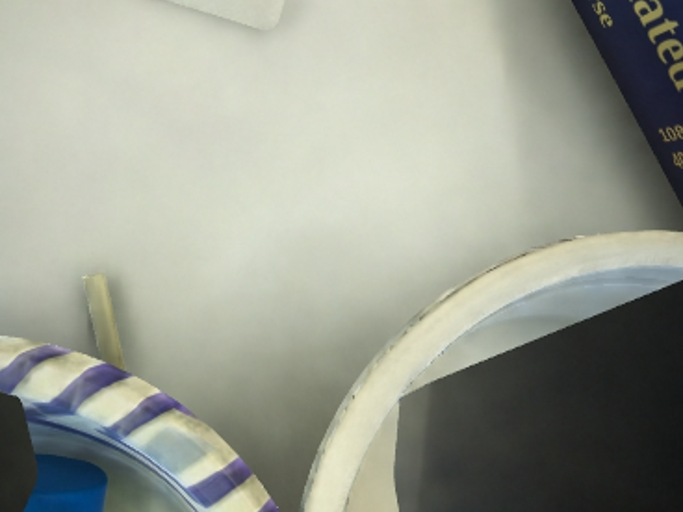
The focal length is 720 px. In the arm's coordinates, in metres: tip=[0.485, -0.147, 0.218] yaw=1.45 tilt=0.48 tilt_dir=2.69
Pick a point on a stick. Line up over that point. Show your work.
Stick: at (101, 286)
Where the gripper would land: (192, 318)
Gap right in the picture ≈ -0.024 m
Gap up in the picture ≈ 0.010 m
Picture right, in the arm's axes = (cos(yaw), sin(yaw)) = (cos(1.45), sin(1.45)) = (0.121, 0.993)
Picture up, in the arm's axes = (-sin(yaw), cos(yaw)) = (-0.993, 0.121)
Move = gap right × picture right + gap up × picture up = -0.024 × (0.121, 0.993) + 0.010 × (-0.993, 0.121) = (-0.013, -0.023) m
Goal = tip + move = (0.485, -0.147) + (-0.013, -0.023) = (0.472, -0.170) m
Length of the move = √((-0.013)² + (-0.023)²) = 0.026 m
Already lined up (within 0.02 m)? 0.026 ≥ 0.02, so no
